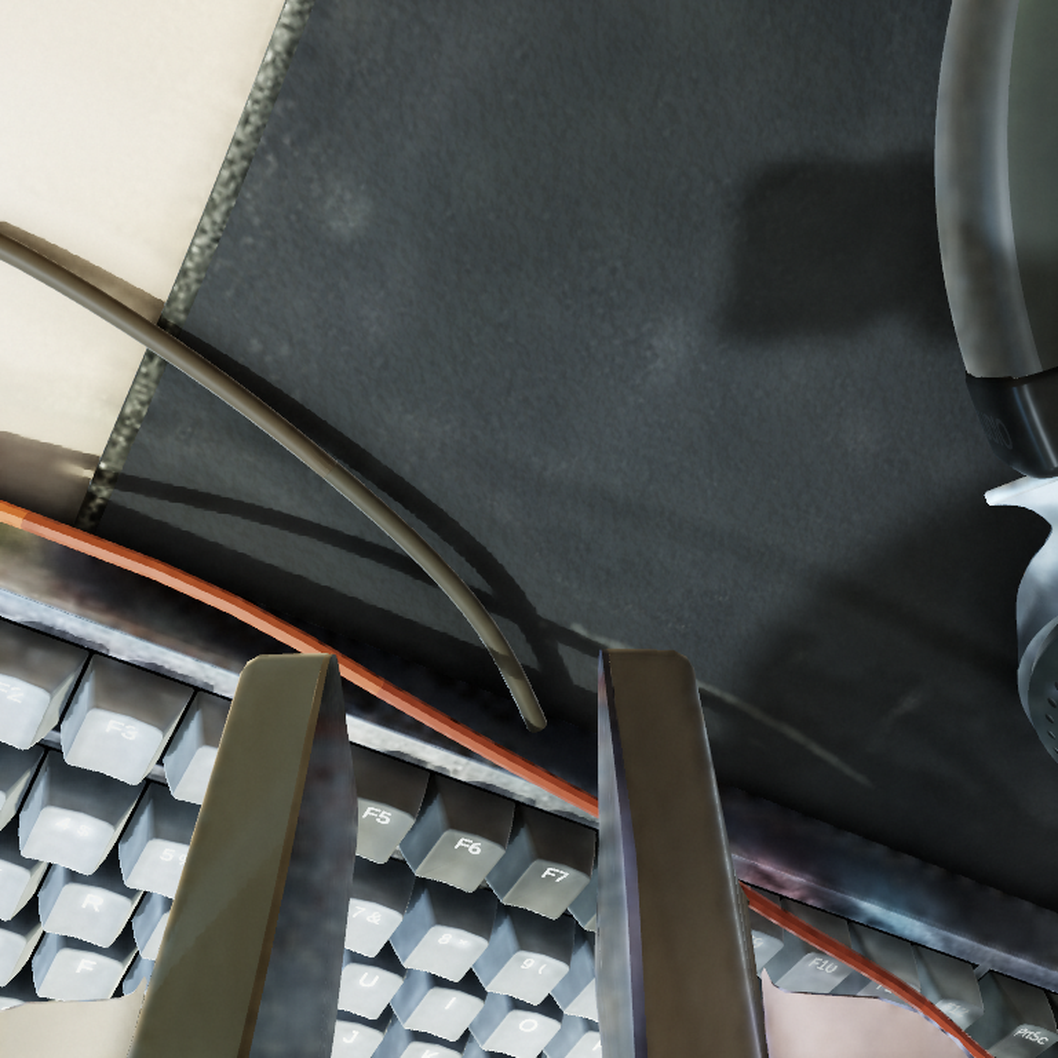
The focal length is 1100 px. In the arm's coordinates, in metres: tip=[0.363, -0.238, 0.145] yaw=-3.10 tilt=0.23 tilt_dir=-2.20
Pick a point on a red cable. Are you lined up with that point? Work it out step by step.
Red cable: at (168, 572)
Spot straight below the gripper: (409, 326)
Offset right in the picture ≈ -0.045 m
Offset up in the picture ≈ -0.036 m
Picture right, in the arm's axes = (cos(yaw), sin(yaw)) = (cos(-3.10), sin(-3.10)) = (-0.999, -0.042)
Picture up, in the arm's axes = (-sin(yaw), cos(yaw)) = (0.042, -0.999)
Move = offset right × picture right + offset up × picture up = -0.045 × (-0.999, -0.042) + (-0.036) × (0.042, -0.999) = (0.043, 0.038) m
New position = tip + move = (0.363, -0.238) + (0.043, 0.038) = (0.406, -0.200) m
Length of the move = √(0.043² + 0.038²) = 0.057 m
Lined up (within 0.02 m)? 0.057 ≥ 0.02, so no
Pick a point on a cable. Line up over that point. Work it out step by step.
Cable: at (413, 544)
Spot straight below the gripper: (409, 326)
Offset right in the picture ≈ -0.002 m
Offset up in the picture ≈ -0.040 m
Picture right, in the arm's axes = (cos(yaw), sin(yaw)) = (cos(-3.10), sin(-3.10)) = (-0.999, -0.042)
Picture up, in the arm's axes = (-sin(yaw), cos(yaw)) = (0.042, -0.999)
Move = offset right × picture right + offset up × picture up = -0.002 × (-0.999, -0.042) + (-0.040) × (0.042, -0.999) = (0.000, 0.040) m
New position = tip + move = (0.363, -0.238) + (0.000, 0.040) = (0.363, -0.198) m
Length of the move = √(0.000² + 0.040²) = 0.040 m
Lined up already (within 0.02 m)? 0.040 ≥ 0.02, so no
